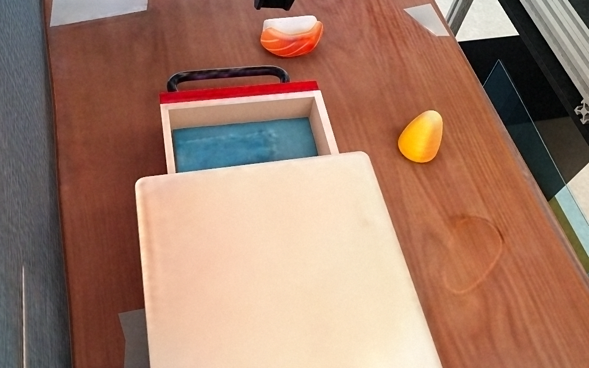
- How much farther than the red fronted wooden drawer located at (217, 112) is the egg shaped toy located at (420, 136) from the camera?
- 0.071 metres
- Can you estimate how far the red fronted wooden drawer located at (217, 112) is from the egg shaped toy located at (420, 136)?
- 0.171 metres
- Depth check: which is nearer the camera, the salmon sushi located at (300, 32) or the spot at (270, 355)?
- The spot at (270, 355)
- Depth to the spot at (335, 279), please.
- 0.304 metres
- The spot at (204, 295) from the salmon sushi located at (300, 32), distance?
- 0.288 metres
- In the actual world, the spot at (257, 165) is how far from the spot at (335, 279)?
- 0.084 metres
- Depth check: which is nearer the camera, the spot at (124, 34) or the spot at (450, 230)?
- The spot at (450, 230)
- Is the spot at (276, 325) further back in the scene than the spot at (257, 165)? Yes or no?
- No
